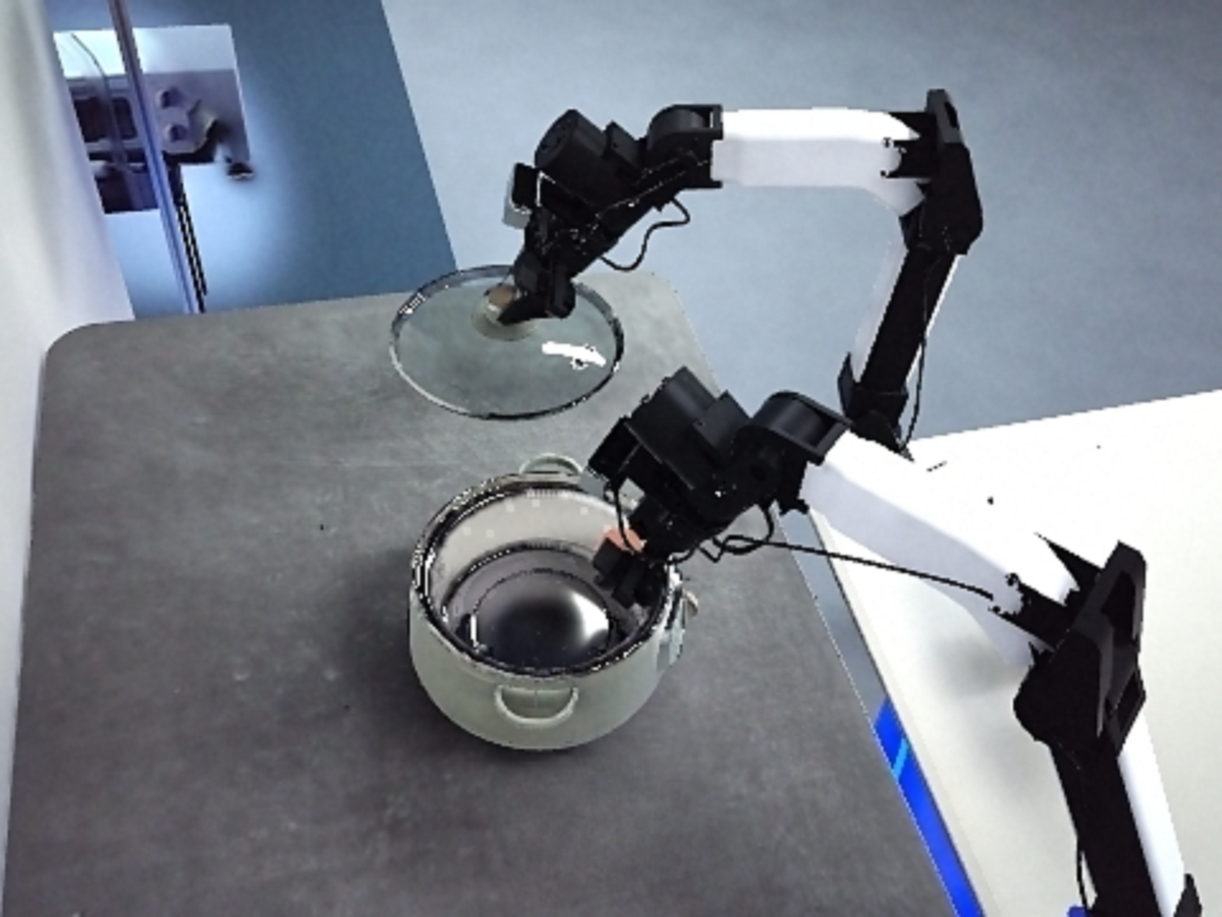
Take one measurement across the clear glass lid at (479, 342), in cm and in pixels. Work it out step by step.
Physical size: about 23.4 cm
Edge pixels: (389, 342), (623, 342)
Size in pixels = 623 - 389 = 234 px
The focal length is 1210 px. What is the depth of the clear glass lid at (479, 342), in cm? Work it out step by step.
Distance = focal length * physical size / size in pixels = 1210 * 23.4 / 234 = 121.0 cm
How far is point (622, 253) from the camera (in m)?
2.872
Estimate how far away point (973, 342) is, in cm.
277.8
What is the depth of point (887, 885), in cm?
107.1
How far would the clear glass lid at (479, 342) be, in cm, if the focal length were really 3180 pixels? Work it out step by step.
Distance = focal length * physical size / size in pixels = 3180 * 23.4 / 234 = 318.0 cm
